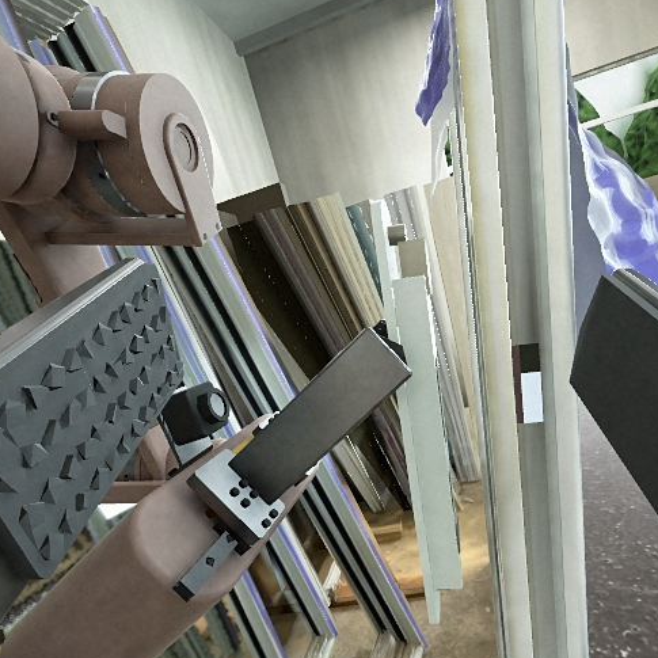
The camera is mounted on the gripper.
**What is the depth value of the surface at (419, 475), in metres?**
0.185 m

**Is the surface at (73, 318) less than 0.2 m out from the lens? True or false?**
true

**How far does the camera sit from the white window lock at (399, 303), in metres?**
0.181 m

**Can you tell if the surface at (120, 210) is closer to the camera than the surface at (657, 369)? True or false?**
false

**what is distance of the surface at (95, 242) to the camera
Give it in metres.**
0.382 m

